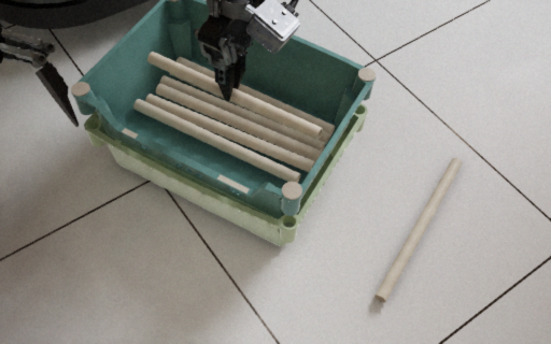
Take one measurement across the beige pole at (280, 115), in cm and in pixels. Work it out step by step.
Actual span ≈ 12.4 cm
Opposite edges: (231, 93), (320, 134)
Span in pixels = √((320 − 231)² + (134 − 93)²) = 98 px
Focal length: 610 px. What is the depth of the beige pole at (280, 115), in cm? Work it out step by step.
Distance from the camera = focal length × actual span / span in pixels = 610 × 12.4 / 98 = 77.2 cm
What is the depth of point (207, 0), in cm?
64.7
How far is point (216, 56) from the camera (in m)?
0.701
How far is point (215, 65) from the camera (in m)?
0.692
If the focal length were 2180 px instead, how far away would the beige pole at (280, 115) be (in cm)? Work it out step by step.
Distance from the camera = focal length × actual span / span in pixels = 2180 × 12.4 / 98 = 275.8 cm
